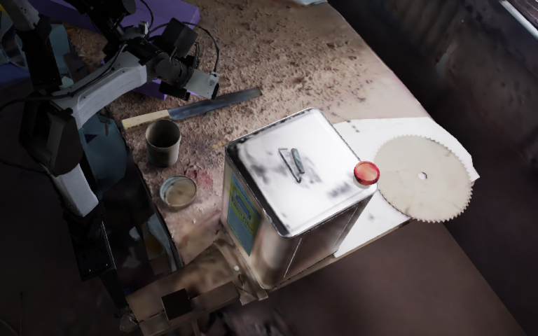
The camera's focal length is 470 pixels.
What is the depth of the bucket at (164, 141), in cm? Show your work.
Physical size ~ 13.4 cm
Edge pixels: (162, 119), (162, 167)
Apparent size = 167 - 119 = 48 px
Distance = focal length * physical size / apparent size = 470 * 13.4 / 48 = 131.2 cm
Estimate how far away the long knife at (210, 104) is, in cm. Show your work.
Physical size ~ 43.3 cm
Edge pixels: (122, 126), (261, 92)
Apparent size = sqrt((261 - 122)**2 + (126 - 92)**2) = 143 px
Distance = focal length * physical size / apparent size = 470 * 43.3 / 143 = 142.3 cm
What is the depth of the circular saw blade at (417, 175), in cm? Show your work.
Physical size ~ 29.3 cm
Edge pixels: (378, 150), (465, 206)
Apparent size = sqrt((465 - 378)**2 + (206 - 150)**2) = 103 px
Distance = focal length * physical size / apparent size = 470 * 29.3 / 103 = 133.7 cm
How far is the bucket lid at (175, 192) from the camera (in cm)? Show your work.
Physical size ~ 9.8 cm
Edge pixels: (159, 192), (197, 192)
Apparent size = 197 - 159 = 38 px
Distance = focal length * physical size / apparent size = 470 * 9.8 / 38 = 121.2 cm
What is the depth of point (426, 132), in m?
1.46
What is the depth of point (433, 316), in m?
2.11
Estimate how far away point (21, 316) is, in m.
1.94
